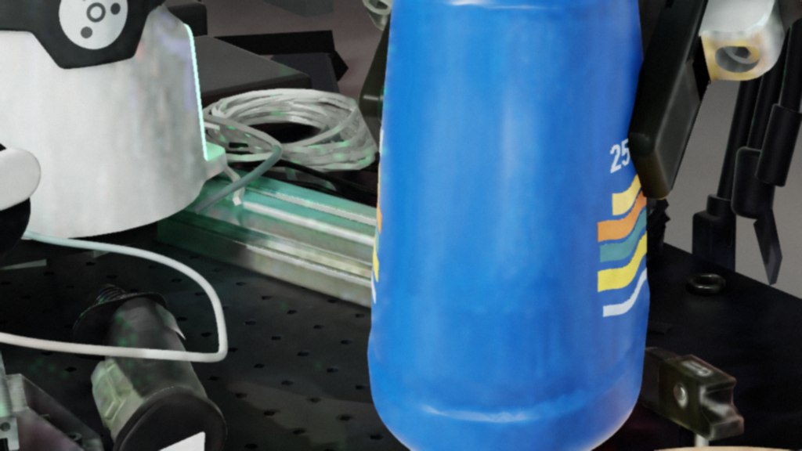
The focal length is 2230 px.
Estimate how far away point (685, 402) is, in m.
0.984
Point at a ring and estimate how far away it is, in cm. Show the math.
Location: (709, 286)
Edges: (685, 285), (725, 285)
Size in the image = 725 - 685 = 40 px
Physical size ≈ 2.1 cm
Depth = focal length · physical size / size in the image = 2230 · 2.1 / 40 = 117.1 cm
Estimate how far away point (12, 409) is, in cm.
93.9
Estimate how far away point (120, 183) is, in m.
1.126
